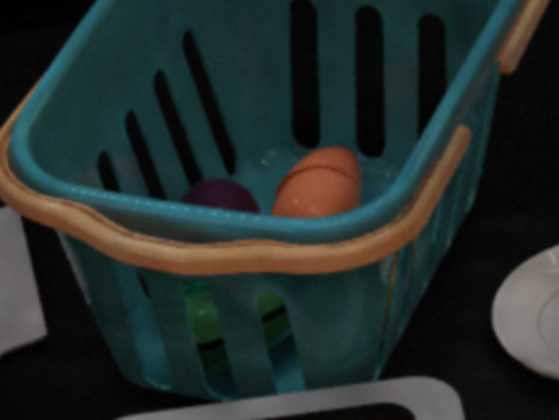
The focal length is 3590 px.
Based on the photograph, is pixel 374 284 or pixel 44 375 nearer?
pixel 374 284

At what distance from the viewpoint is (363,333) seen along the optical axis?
1477mm

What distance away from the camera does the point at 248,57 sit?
5.394 feet

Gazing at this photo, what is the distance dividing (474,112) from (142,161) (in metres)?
0.200

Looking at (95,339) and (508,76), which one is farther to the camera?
(508,76)

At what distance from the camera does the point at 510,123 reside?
1.678 metres

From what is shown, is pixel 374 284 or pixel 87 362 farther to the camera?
pixel 87 362

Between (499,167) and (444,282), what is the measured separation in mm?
87

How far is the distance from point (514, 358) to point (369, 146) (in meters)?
0.185

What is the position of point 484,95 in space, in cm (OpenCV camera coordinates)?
(8.9, -4.9, 155.2)

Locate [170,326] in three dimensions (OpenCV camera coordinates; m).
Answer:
(-0.045, 0.048, 1.496)

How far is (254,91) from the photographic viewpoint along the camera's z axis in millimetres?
1651

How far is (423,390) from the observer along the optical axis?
1.474 metres

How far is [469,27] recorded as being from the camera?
62.98 inches

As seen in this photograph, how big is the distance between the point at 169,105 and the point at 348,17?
0.131 m

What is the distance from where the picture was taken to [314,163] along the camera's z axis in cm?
160.1

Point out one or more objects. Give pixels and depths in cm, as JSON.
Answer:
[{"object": "teal basket", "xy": [104, 243], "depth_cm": 142.2}]

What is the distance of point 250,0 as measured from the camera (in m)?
1.633
